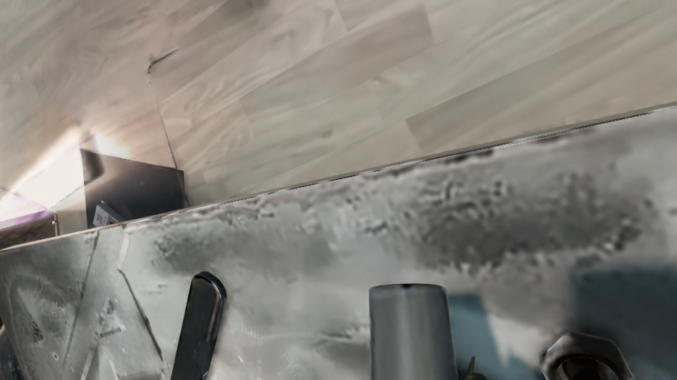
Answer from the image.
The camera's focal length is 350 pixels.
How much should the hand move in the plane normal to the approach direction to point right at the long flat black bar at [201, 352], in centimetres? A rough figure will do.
10 cm left; 8 cm down
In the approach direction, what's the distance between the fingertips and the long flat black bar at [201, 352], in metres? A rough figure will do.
0.07 m
